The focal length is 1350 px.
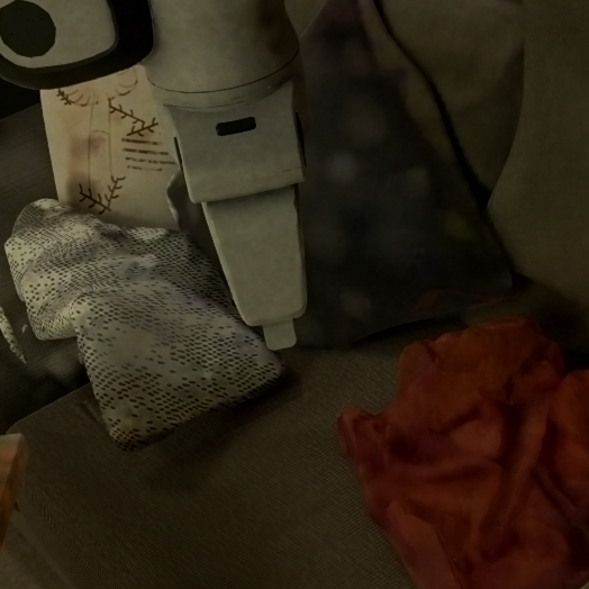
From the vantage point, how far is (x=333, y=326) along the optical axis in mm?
1874

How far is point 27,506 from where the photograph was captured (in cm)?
186.4

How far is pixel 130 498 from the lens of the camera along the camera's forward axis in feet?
5.60

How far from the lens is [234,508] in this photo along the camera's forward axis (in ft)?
5.44

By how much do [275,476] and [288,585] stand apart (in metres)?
0.19

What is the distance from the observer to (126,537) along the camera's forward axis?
1.65 metres

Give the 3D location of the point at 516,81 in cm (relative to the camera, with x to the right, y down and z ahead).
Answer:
(28.6, -27.4, 174.4)

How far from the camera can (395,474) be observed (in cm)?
154.0

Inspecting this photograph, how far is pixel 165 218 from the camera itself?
2.24 m

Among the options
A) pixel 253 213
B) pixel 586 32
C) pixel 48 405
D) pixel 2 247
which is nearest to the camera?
pixel 253 213

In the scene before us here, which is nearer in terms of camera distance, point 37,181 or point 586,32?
point 586,32

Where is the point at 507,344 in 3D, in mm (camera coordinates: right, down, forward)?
(252, 59, 1599)

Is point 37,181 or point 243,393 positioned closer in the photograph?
point 243,393

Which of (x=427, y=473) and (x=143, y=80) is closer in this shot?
(x=427, y=473)

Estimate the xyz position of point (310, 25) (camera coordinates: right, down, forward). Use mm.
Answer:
(23, -382, 1924)

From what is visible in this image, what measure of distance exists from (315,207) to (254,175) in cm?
115.9

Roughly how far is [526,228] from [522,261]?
0.04 meters

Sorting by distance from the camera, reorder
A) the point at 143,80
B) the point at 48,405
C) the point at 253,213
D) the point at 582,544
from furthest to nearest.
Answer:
the point at 143,80
the point at 48,405
the point at 582,544
the point at 253,213

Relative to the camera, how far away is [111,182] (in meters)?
2.22

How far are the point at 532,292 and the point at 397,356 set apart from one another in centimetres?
20.8

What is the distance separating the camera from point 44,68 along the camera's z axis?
717 millimetres

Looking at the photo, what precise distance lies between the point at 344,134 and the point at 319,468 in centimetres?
45.3

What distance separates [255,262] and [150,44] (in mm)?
128
